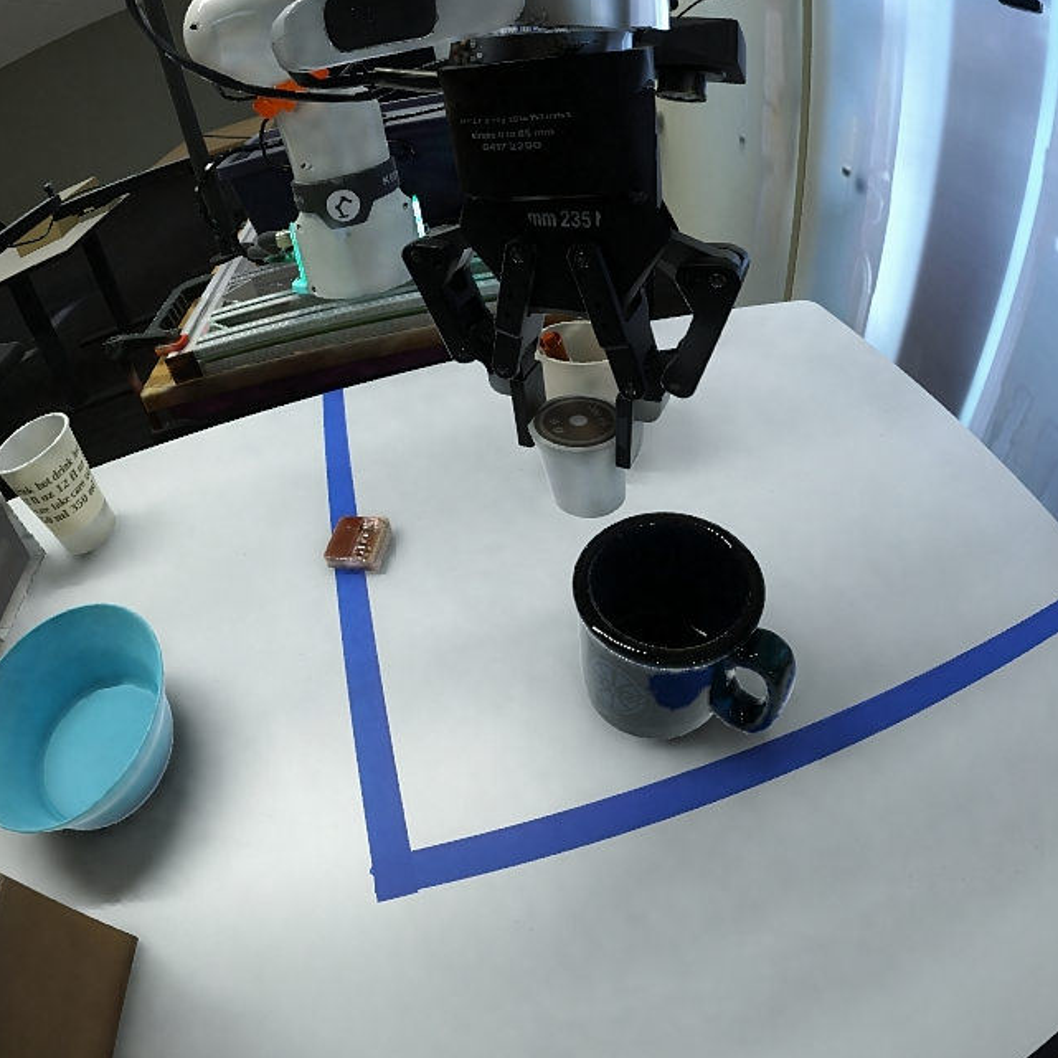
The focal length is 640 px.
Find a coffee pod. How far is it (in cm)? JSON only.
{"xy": [562, 429], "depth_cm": 27.8}
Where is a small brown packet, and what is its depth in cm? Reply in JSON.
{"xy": [370, 537], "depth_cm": 48.7}
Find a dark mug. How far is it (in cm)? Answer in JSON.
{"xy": [637, 672], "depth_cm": 31.0}
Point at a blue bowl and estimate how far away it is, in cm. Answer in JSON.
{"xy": [94, 748], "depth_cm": 39.8}
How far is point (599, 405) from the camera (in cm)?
28.8
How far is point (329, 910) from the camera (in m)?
0.315
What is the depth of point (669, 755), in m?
0.353
